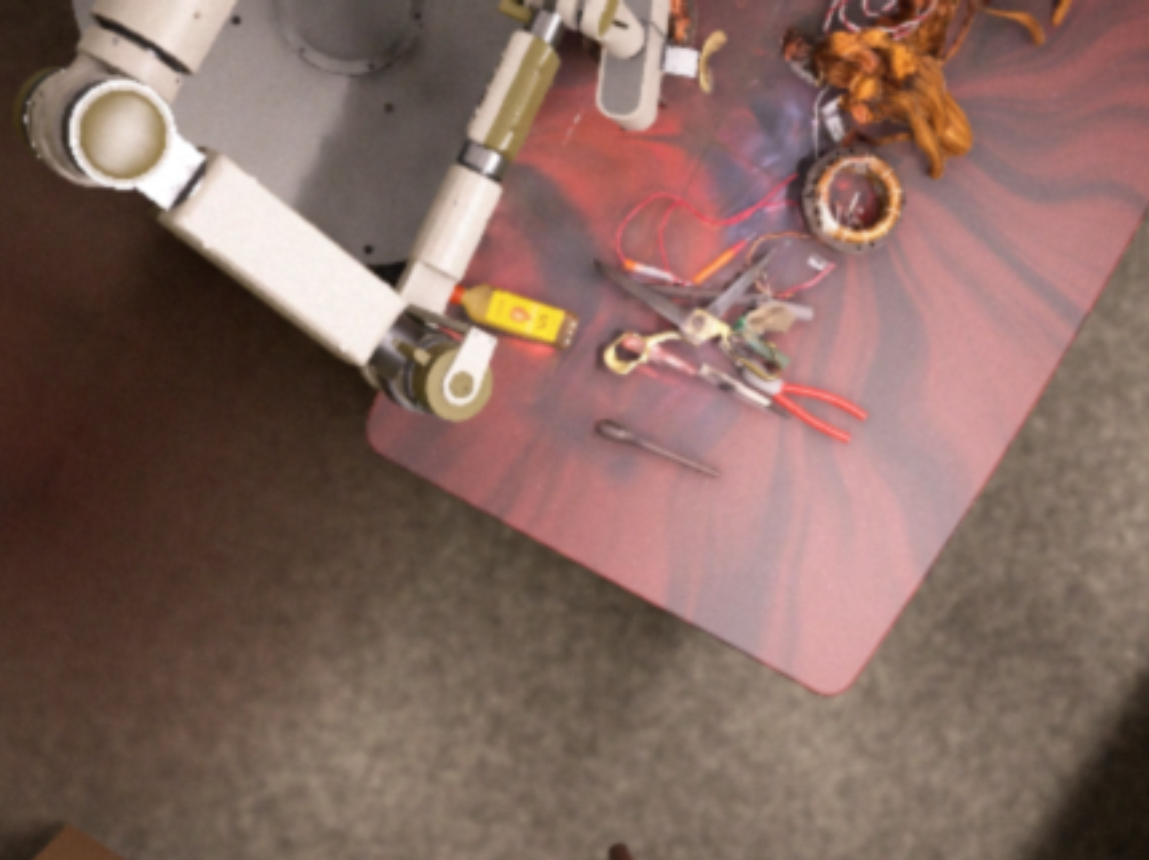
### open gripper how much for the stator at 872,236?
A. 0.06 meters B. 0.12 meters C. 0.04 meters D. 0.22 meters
B.

